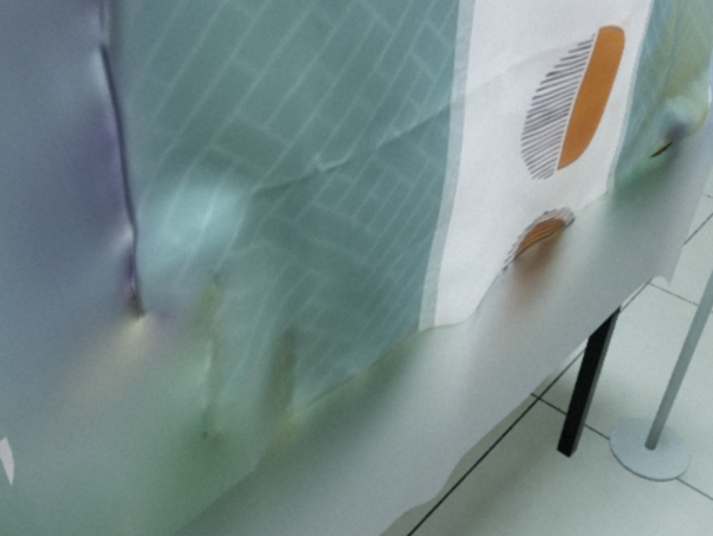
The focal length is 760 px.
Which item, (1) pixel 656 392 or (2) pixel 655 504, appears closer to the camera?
(2) pixel 655 504

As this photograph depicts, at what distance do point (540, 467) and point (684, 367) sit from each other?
0.337 metres

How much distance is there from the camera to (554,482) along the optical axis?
145.7 centimetres

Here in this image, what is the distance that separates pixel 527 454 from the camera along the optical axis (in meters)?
1.509

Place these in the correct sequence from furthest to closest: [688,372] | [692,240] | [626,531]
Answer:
[692,240] → [688,372] → [626,531]

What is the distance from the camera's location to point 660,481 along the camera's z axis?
146.2 cm

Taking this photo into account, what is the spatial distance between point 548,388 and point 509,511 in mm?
348

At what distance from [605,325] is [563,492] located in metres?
0.357

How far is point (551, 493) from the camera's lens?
1436mm

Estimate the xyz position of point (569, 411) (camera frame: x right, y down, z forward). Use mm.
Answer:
(409, 276, 1450)

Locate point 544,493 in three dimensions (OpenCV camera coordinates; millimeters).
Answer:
(357, 428, 1436)

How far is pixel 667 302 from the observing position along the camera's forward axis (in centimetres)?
191.4

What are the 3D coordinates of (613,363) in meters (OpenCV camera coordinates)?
(0.590, 0.218, 1.728)

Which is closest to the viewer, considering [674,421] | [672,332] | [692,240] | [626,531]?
[626,531]

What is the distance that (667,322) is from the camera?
184.8 centimetres

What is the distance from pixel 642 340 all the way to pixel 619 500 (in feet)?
1.601

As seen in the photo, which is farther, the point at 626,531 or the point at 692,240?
the point at 692,240

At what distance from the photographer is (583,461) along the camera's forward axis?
1.499 m

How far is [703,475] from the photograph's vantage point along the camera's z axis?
1.479 m

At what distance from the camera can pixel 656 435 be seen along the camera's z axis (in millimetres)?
1486

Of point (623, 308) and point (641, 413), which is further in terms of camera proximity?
point (623, 308)

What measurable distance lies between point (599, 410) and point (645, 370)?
187mm

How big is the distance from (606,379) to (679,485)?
291 mm
